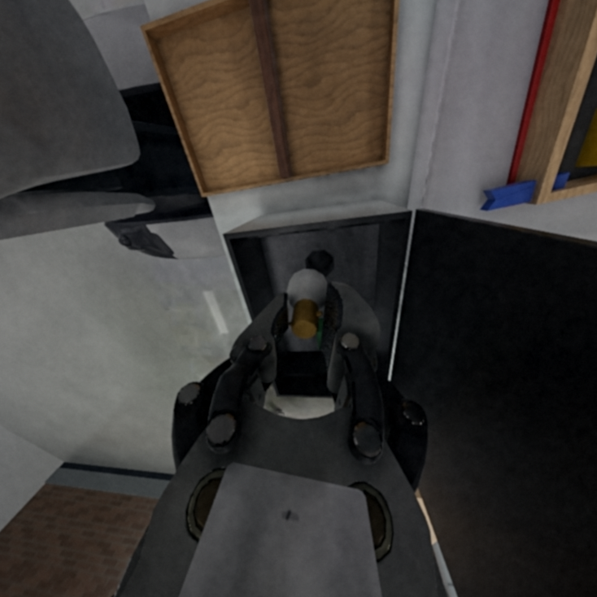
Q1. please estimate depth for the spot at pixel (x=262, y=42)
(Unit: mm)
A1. 129 millimeters, roughly.

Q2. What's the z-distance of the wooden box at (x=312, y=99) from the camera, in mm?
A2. The wooden box at (x=312, y=99) sits about 156 millimeters away.

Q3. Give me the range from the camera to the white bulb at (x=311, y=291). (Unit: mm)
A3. About 122 millimeters from the camera.

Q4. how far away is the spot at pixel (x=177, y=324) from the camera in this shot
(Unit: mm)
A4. It's 1421 millimeters away.

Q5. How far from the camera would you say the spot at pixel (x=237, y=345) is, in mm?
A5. It's about 92 millimeters away.

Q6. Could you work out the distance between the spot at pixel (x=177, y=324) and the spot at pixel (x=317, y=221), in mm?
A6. The distance is about 1599 millimeters.

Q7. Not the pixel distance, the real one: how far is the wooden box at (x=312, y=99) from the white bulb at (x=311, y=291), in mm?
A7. Straight line: 168 millimeters.

